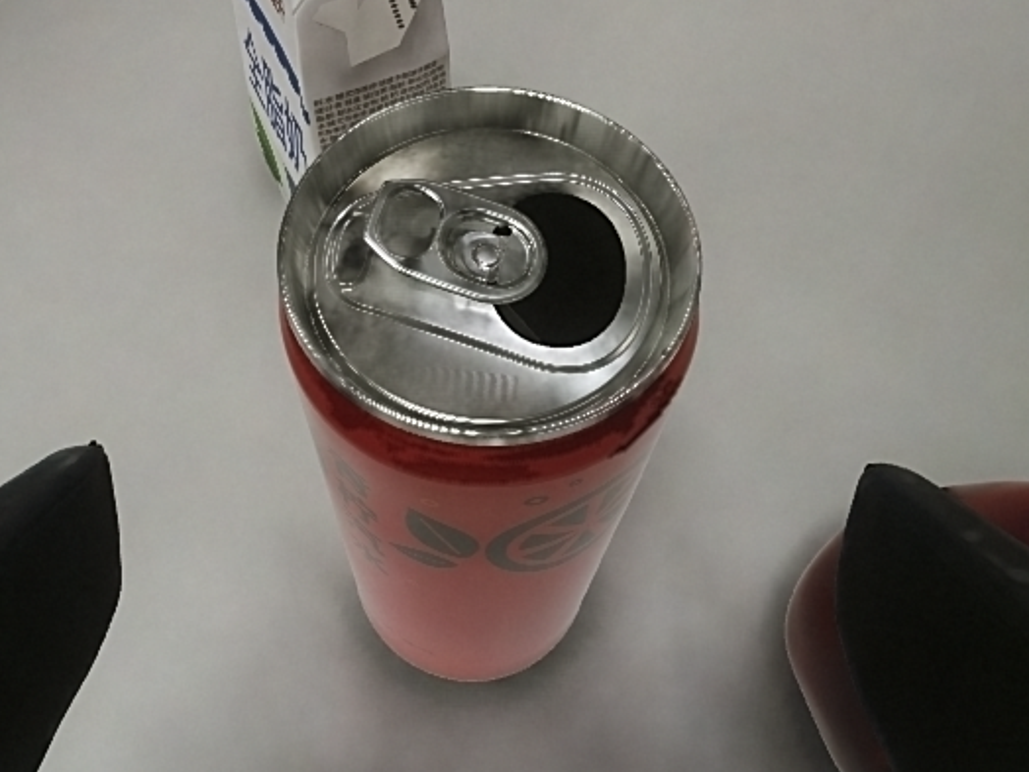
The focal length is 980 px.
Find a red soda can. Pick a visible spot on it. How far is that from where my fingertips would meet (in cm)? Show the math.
Where the fingertips would meet: pixel (470, 519), depth ≈ 12.4 cm
Red soda can: pixel (541, 329), depth ≈ 18.8 cm
Forward = object depth - fingertip depth = 18.8 - 12.4 = 6.4 cm
Right of the fingertips ≈ 1.7 cm
Down from the fingertips ≈ -2.3 cm
Straight-line distance = √(forward² + right² + down²) = √(6.4² + 1.7² + (-2.3)²) = 7.0 cm
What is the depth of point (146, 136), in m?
0.326
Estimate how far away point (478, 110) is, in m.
0.139
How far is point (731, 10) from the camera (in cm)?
35.0
